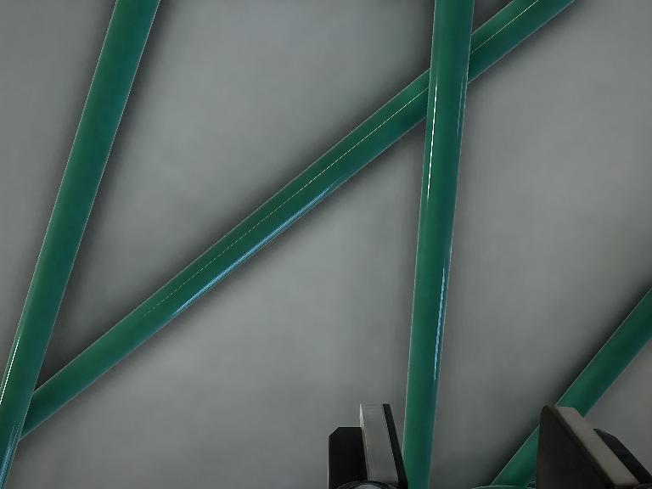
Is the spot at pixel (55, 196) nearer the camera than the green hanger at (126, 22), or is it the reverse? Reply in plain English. That's the green hanger at (126, 22).
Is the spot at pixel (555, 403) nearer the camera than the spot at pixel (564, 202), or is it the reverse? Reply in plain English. That's the spot at pixel (564, 202).
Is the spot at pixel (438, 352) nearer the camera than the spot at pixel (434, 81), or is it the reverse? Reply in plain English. That's the spot at pixel (434, 81).
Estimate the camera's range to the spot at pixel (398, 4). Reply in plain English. Its depth is about 162 mm.
